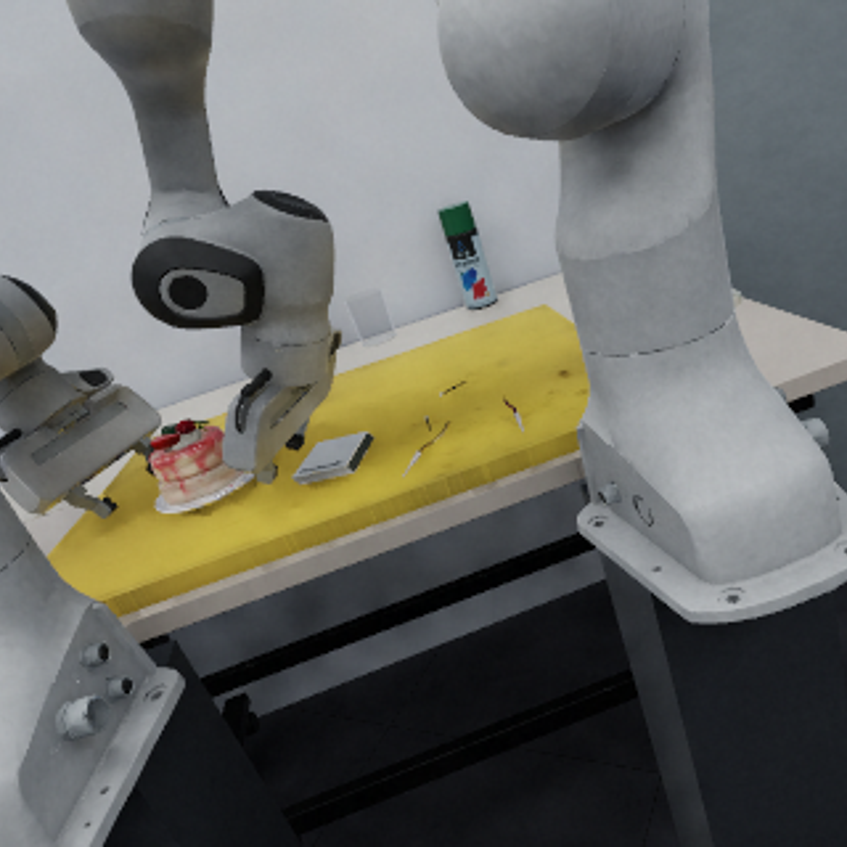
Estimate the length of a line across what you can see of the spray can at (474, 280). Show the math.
Real size ≈ 14.9 cm
Edges: (461, 232), (483, 309)
Size in the image = √((483 − 461)² + (309 − 232)²) = 80 px
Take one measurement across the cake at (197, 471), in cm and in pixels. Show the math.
Real size ≈ 9.8 cm
Edges: (181, 421), (209, 504)
Size in the image = √((209 − 181)² + (504 − 421)²) = 88 px
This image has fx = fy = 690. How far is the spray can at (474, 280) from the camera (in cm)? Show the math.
Distance from the camera = focal length × real size / size in the image = 690 × 14.9 / 80 = 128.5 cm
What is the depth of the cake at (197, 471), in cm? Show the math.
Distance from the camera = focal length × real size / size in the image = 690 × 9.8 / 88 = 76.8 cm
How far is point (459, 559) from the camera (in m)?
1.628
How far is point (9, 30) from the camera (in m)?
1.108
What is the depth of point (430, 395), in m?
0.904
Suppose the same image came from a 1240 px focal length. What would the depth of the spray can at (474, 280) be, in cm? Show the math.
Distance from the camera = focal length × real size / size in the image = 1240 × 14.9 / 80 = 230.9 cm
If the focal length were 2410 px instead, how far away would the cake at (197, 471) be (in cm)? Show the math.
Distance from the camera = focal length × real size / size in the image = 2410 × 9.8 / 88 = 268.4 cm
